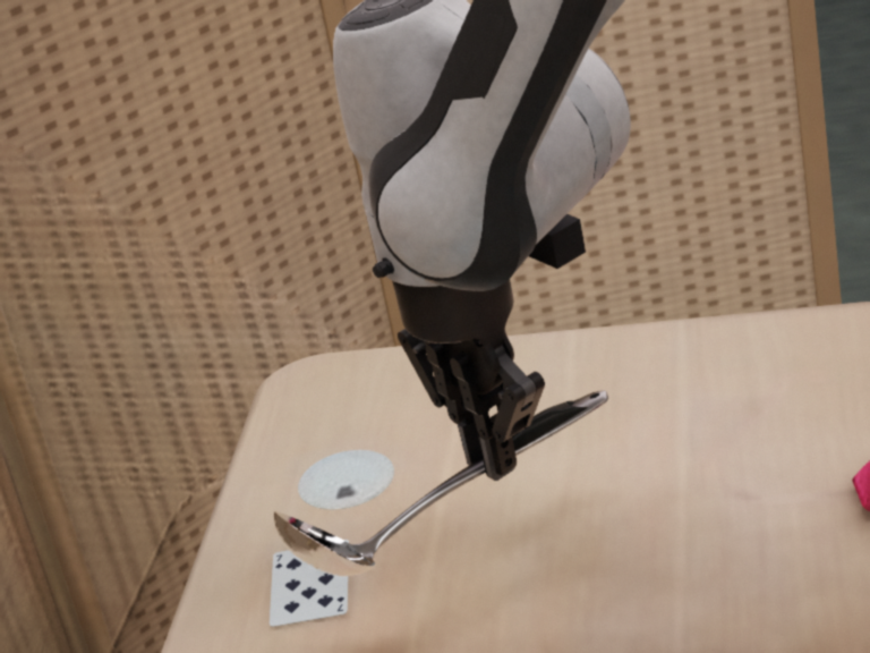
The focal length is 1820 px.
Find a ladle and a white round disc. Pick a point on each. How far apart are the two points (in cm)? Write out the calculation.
Ladle: pixel (317, 556), depth ≈ 115.3 cm
White round disc: pixel (333, 491), depth ≈ 142.9 cm
Difference across the image ≈ 1.7 cm
Depth difference = 142.9 - 115.3 = 27.6 cm
Straight-line distance = sqrt(difference across the image^2 + depth difference^2) = sqrt(1.7^2 + 27.6^2) = 27.7 cm
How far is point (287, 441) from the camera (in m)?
1.508
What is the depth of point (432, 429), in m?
1.483
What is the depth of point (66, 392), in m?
1.801
